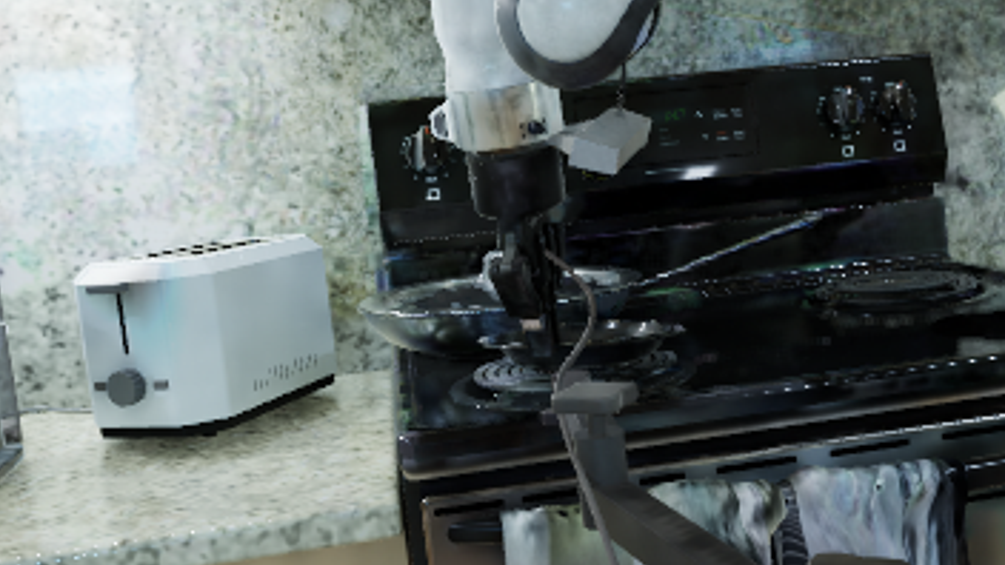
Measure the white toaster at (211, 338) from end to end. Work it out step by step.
Physical span ≈ 27.9 cm
Edges: (86, 358), (330, 320)
Apparent span = √((330 - 86)² + (358 - 320)²) = 247 px
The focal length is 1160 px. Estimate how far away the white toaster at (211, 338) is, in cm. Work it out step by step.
Distance = focal length × physical span / apparent span = 1160 × 27.9 / 247 = 131.0 cm
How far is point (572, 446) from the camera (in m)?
0.632
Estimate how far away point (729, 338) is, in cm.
121.1
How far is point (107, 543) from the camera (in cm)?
90.6
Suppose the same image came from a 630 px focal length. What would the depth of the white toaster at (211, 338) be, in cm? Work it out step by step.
Distance = focal length × physical span / apparent span = 630 × 27.9 / 247 = 71.2 cm
